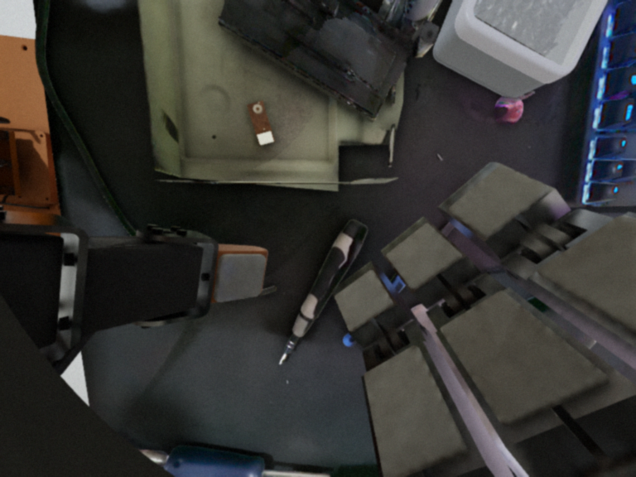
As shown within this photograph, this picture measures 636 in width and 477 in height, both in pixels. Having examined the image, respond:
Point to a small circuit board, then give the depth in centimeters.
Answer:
[265,136], 17.6 centimeters

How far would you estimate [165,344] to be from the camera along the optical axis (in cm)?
20.4

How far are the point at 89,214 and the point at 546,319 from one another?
0.285m

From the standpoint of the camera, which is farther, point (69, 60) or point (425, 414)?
point (69, 60)

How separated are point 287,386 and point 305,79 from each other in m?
0.269

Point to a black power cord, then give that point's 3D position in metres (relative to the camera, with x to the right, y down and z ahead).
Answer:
(82, 149), at (-0.182, -0.069, 0.172)

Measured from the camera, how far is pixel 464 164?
0.203m

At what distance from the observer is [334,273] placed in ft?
0.609

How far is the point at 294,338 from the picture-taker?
0.660 ft

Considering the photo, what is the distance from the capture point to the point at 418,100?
192mm

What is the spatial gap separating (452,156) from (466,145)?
0.051ft

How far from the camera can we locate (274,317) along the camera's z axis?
20.8 cm

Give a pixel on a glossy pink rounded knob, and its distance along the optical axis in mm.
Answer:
(507, 113), 194 mm

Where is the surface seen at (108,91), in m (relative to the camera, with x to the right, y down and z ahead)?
(-0.162, -0.113, 0.172)

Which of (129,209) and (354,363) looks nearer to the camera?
(129,209)

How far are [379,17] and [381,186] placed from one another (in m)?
0.115

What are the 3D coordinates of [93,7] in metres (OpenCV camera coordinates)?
(-0.165, -0.170, 0.164)

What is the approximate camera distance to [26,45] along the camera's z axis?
0.516 m

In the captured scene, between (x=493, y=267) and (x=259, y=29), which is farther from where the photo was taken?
(x=493, y=267)

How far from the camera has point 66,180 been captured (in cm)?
17.8
